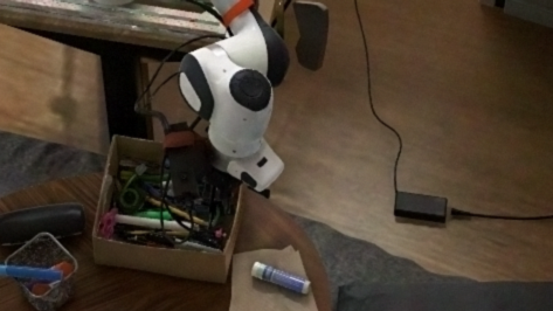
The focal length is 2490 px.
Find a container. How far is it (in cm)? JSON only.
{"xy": [39, 304], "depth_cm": 417.7}
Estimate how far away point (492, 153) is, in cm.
545.0
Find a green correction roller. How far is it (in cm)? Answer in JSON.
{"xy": [126, 199], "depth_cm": 427.0}
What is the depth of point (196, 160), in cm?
398.2
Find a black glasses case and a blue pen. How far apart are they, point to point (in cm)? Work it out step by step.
Black glasses case: at (35, 221), depth ≈ 428.2 cm
Blue pen: at (36, 273), depth ≈ 413.8 cm
Gap across the image ≈ 8.8 cm
Depth gap = 428.2 − 413.8 = 14.4 cm
Distance = √(gap across the image² + depth gap²) = √(8.8² + 14.4²) = 16.9 cm
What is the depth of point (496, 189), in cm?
540.3
